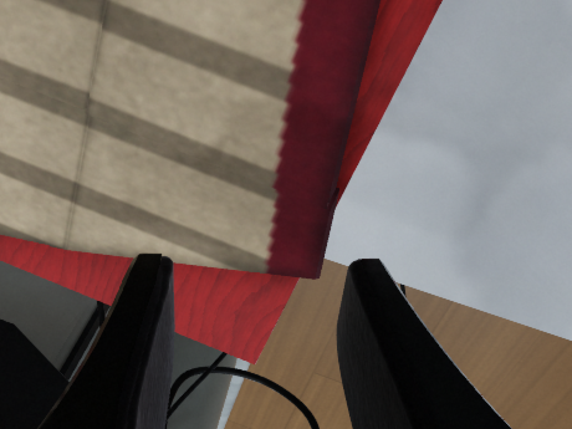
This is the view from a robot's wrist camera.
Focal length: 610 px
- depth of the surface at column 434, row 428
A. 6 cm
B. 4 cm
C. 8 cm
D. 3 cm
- C
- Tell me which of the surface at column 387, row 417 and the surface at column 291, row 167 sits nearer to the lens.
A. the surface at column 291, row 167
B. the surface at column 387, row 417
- B
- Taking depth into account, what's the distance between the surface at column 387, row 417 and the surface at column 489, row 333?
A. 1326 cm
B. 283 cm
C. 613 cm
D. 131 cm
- D
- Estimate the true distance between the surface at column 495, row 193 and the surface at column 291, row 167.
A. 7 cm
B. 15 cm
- B
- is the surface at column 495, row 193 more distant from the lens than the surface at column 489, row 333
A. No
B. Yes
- A
